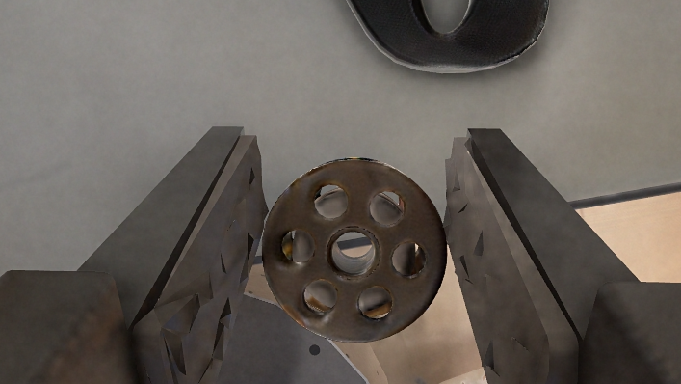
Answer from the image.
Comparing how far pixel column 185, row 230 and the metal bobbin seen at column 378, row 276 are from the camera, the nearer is pixel column 185, row 230.
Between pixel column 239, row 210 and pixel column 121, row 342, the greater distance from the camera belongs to pixel column 239, row 210.
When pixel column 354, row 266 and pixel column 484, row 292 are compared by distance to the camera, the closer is pixel column 484, row 292.
